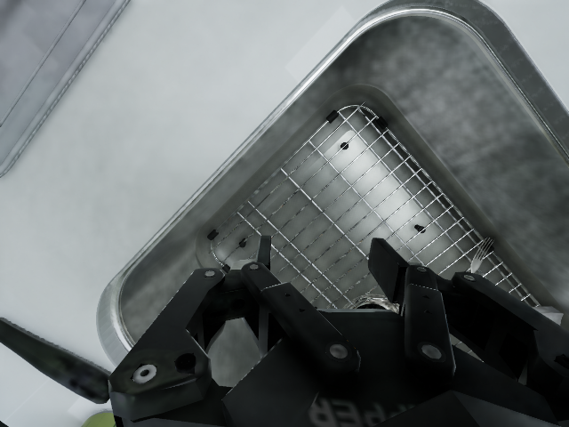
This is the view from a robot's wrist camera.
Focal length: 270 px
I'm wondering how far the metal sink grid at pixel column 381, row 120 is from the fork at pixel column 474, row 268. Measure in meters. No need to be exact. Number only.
0.29

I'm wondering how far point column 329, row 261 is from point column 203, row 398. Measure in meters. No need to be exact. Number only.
0.43

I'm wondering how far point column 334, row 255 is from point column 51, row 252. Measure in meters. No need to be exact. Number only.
0.39

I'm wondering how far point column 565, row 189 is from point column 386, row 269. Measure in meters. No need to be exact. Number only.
0.23

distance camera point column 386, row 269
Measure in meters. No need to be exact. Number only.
0.14

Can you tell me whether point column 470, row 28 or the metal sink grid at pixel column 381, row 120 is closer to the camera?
point column 470, row 28

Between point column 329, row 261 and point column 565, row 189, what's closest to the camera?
point column 565, row 189

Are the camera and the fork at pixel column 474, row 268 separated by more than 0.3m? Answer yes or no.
Yes.

